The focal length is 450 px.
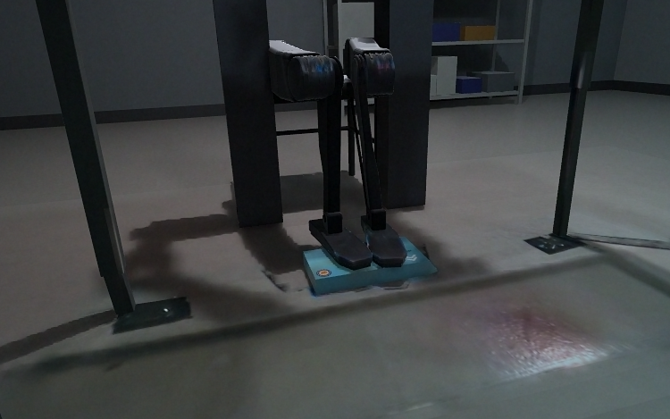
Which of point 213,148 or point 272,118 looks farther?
point 213,148

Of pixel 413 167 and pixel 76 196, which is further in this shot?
pixel 76 196

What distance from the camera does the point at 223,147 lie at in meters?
2.573

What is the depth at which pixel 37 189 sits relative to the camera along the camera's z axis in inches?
74.57

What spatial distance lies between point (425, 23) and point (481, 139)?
1.340 m

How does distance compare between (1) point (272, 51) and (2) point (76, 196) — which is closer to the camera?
(1) point (272, 51)

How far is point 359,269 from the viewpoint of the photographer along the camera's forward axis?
1053mm

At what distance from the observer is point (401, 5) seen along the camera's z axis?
1.319 metres

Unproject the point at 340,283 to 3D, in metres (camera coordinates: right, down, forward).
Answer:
(0.014, 0.172, 1.036)

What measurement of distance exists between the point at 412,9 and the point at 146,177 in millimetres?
1362

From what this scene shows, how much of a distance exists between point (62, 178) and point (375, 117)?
149.5 centimetres

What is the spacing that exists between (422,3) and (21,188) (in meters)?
1.780

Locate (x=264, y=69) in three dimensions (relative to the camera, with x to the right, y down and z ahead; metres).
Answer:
(-0.201, -0.401, 1.280)

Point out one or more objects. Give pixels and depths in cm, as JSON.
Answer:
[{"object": "teal box", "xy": [317, 259], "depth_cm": 110.8}]

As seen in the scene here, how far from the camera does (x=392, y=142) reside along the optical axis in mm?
1454

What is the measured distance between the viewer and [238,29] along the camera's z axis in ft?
4.029

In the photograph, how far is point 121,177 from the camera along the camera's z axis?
2039 mm

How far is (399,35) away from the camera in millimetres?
1346
